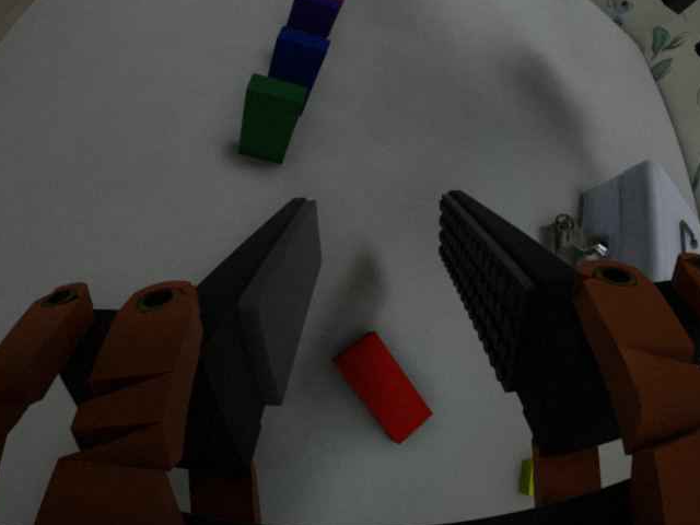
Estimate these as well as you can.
The gap from the gripper tips to the green domino located at (271, 116) is around 2.1 inches.
In this image, the silver cash box key sits on the gripper's right.
The approach-axis offset between the TCP and the silver cash box key is 3.0 inches.
To be level with pixel (566, 62), the gripper must still advance 8.5 inches.
